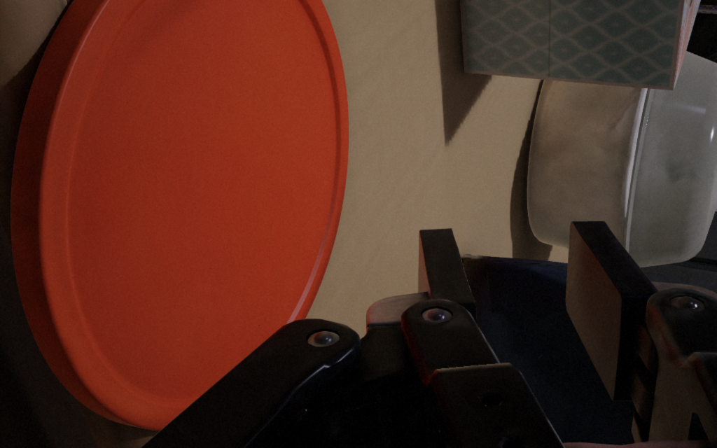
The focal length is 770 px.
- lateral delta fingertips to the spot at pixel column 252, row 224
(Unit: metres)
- 0.069 metres to the left.
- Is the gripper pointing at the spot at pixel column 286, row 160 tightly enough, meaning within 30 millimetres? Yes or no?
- no
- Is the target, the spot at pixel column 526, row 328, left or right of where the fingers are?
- From what I can see, right.
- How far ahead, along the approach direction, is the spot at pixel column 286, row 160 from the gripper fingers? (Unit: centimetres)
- 10.8 centimetres.
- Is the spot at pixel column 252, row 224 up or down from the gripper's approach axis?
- Go down.
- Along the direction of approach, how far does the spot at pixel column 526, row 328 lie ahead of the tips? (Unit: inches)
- The spot at pixel column 526, row 328: 11.1 inches.
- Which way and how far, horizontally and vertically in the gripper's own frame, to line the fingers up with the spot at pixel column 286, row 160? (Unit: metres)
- It's 0.059 metres to the left and 0.010 metres down.
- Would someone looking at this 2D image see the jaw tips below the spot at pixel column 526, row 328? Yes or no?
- No.
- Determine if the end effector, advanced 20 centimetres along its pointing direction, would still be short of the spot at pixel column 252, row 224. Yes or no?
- no
